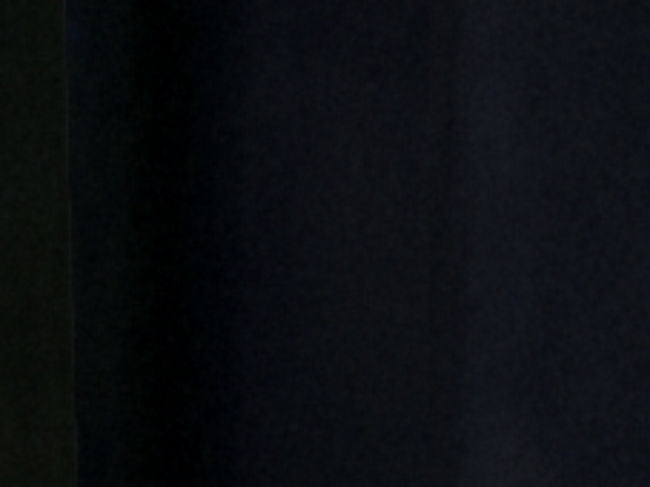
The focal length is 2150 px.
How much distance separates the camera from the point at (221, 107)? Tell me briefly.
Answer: It's about 617 mm away.
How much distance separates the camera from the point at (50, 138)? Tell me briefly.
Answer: It's about 601 mm away.
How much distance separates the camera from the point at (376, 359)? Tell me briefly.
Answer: It's about 600 mm away.
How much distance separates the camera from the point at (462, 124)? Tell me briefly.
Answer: It's about 576 mm away.
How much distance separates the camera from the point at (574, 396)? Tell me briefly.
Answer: It's about 639 mm away.
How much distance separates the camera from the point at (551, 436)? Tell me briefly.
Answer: It's about 632 mm away.
